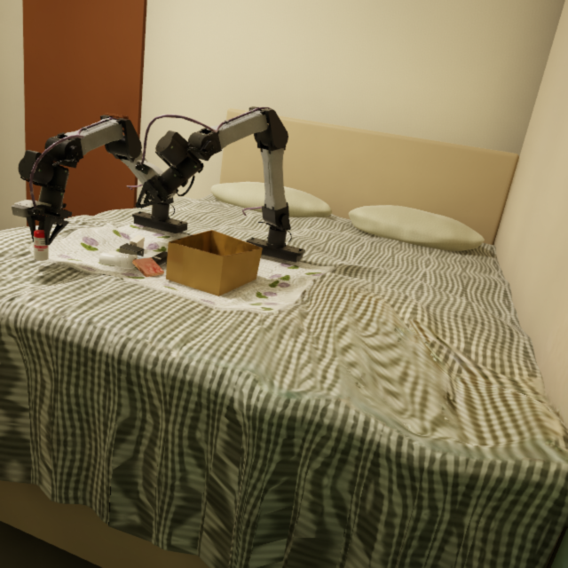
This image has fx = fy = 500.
Measured point to point, the white handheld appliance at x=121, y=261 and the pink compact at x=144, y=264 are seven centimetres apart.
The distance between the lens and the pink compact at x=144, y=264 is one hundred forty-eight centimetres.
The depth of the white handheld appliance at x=121, y=261 is one hundred forty-nine centimetres.
The distance of the spot at pixel x=233, y=300 from the brown cardboard box at x=196, y=267 is about fifteen centimetres.
Measured from the camera, the spot at pixel x=218, y=43 is two hundred eighty-three centimetres away.
Comparing the pillow at x=409, y=226 with the brown cardboard box at x=196, y=267, the object at greater depth is the pillow.
